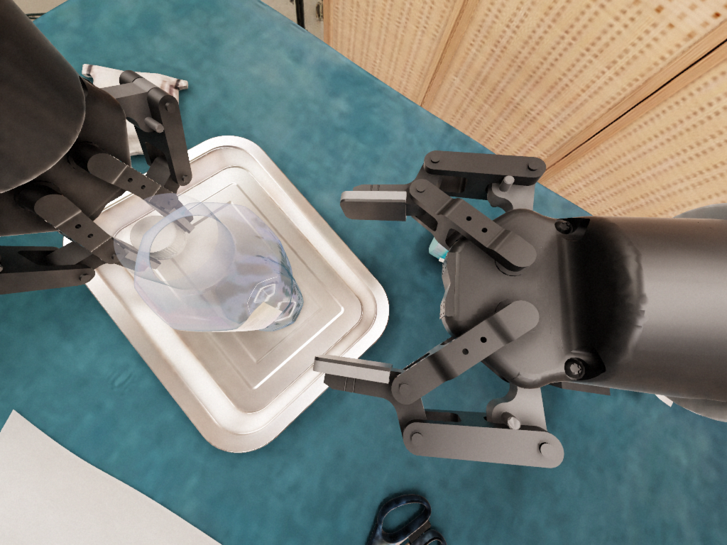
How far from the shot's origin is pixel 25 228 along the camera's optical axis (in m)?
0.113

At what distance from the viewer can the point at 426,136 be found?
32.0 cm

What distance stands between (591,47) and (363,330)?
0.867 m

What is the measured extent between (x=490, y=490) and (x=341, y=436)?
0.152 meters

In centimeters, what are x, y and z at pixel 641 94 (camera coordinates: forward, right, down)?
(59.7, 65.6, -42.0)

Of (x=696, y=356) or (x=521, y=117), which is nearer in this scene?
(x=696, y=356)

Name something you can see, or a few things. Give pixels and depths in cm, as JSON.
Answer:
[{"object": "scissors", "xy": [405, 532], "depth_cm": 21.4}, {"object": "clear plastic bottle", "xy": [232, 260], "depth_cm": 8.9}]

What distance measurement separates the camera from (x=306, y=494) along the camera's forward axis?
0.216m

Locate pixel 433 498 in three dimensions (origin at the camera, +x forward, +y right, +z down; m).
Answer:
(0.231, 0.064, 0.206)

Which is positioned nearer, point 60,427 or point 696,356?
point 696,356

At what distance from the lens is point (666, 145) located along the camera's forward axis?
629 mm

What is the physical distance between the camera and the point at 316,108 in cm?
30.4

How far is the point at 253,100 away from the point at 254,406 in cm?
32.7

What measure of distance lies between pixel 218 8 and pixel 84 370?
1.396ft

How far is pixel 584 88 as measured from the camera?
2.146ft

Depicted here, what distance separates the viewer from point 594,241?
0.100m

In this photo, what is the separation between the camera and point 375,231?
0.920 feet

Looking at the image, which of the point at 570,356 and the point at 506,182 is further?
the point at 506,182
